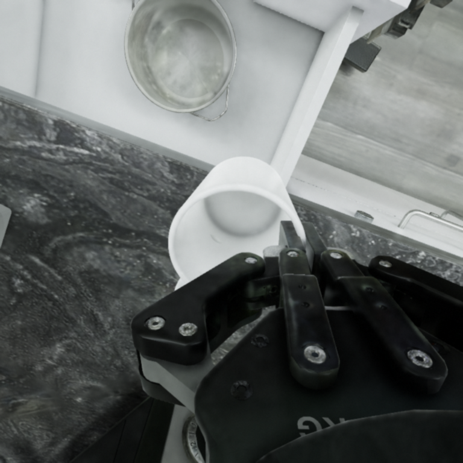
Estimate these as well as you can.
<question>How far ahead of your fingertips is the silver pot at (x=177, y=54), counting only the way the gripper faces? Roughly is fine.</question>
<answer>about 27 centimeters</answer>
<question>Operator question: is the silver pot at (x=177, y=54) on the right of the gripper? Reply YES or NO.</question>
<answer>NO</answer>
